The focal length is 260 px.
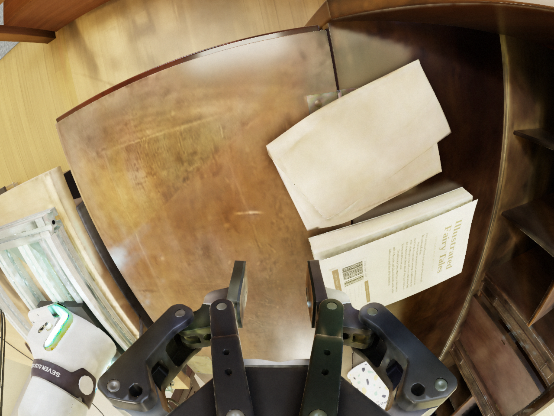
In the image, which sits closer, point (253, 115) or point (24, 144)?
point (253, 115)

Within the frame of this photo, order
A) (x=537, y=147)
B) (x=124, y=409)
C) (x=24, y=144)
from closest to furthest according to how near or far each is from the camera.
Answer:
(x=124, y=409), (x=537, y=147), (x=24, y=144)

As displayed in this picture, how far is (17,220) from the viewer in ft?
0.964

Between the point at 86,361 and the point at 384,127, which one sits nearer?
the point at 384,127

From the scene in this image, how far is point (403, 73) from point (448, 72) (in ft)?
0.196

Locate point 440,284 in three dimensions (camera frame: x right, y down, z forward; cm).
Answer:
(24.9, 11.6, 33.0)

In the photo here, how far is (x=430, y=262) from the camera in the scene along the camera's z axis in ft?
0.913

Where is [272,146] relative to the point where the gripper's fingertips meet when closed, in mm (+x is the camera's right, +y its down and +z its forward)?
(-5, -95, 68)

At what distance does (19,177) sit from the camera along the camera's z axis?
0.963 meters

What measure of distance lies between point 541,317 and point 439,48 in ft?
1.282

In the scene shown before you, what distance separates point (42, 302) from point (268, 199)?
19.74 inches

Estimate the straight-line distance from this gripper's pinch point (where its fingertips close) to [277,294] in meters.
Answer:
0.179

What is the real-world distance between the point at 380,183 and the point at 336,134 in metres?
0.069

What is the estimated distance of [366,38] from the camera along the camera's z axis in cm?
18.7

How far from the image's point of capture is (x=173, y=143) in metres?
0.241

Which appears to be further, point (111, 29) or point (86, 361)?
point (111, 29)

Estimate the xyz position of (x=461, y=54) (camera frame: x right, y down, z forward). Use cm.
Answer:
(19.3, -16.0, 19.0)

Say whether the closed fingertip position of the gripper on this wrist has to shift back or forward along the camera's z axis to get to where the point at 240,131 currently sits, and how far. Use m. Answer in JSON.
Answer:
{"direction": "forward", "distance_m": 0.071}

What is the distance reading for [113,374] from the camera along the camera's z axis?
72 millimetres

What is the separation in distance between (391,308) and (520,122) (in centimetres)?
32.3

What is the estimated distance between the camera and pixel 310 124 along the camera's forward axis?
21.9 centimetres

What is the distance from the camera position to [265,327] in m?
0.363

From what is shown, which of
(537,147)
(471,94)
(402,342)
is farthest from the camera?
(537,147)

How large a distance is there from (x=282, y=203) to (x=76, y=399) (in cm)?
43.6

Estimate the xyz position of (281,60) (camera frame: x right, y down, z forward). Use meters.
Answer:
(0.004, -0.126, 0.200)

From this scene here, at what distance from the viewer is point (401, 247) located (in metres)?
0.256

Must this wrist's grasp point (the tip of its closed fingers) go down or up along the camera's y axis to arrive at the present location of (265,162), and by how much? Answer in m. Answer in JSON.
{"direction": "up", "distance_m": 0.083}
